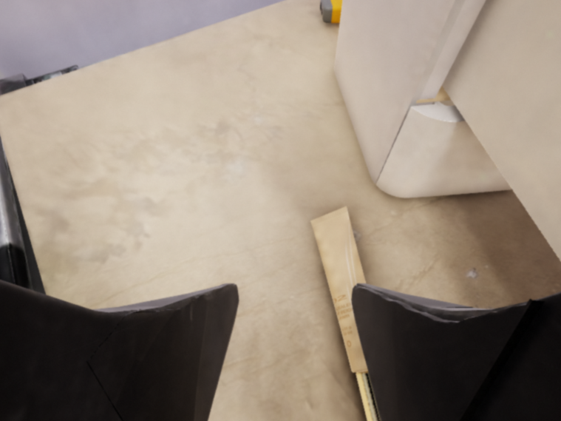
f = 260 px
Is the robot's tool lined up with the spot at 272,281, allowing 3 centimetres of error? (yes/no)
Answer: No
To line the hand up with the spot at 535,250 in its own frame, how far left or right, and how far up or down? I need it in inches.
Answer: Right by 6.6 inches; down by 1.3 inches
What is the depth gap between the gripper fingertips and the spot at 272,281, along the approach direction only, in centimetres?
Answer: 3.7 centimetres
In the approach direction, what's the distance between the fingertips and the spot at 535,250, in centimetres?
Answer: 5.7 centimetres
